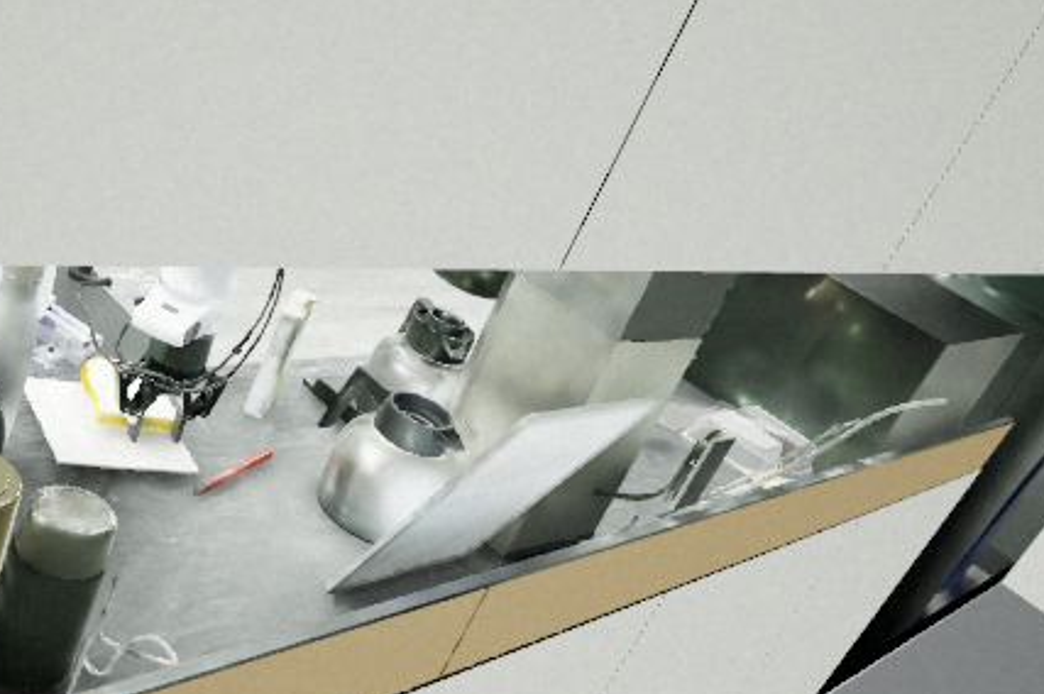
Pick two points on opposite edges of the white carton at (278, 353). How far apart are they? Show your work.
Physical size: about 18.6 cm
Edges: (247, 412), (310, 295)
Apparent size = sqrt((310 - 247)^2 + (412 - 295)^2) = 133 px
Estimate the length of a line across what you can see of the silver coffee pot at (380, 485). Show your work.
Physical size: about 20.0 cm
Edges: (334, 522), (423, 396)
Apparent size = sqrt((423 - 334)^2 + (522 - 396)^2) = 154 px
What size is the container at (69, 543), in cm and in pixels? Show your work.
Physical size: about 7.9 cm
Edges: (22, 517), (110, 547)
Apparent size = sqrt((110 - 22)^2 + (547 - 517)^2) = 93 px
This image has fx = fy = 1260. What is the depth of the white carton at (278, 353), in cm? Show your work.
Distance from the camera = focal length * physical size / apparent size = 1260 * 18.6 / 133 = 176.2 cm
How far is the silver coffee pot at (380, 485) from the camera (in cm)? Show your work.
Distance from the camera = focal length * physical size / apparent size = 1260 * 20.0 / 154 = 163.6 cm
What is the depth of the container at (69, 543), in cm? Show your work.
Distance from the camera = focal length * physical size / apparent size = 1260 * 7.9 / 93 = 107.0 cm
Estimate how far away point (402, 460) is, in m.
1.557
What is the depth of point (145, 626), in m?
1.286
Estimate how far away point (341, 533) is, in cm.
159.0
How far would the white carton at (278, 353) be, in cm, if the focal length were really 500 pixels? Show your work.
Distance from the camera = focal length * physical size / apparent size = 500 * 18.6 / 133 = 69.9 cm
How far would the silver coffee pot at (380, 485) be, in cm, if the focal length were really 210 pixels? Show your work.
Distance from the camera = focal length * physical size / apparent size = 210 * 20.0 / 154 = 27.3 cm
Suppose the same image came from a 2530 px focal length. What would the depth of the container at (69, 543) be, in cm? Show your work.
Distance from the camera = focal length * physical size / apparent size = 2530 * 7.9 / 93 = 214.9 cm
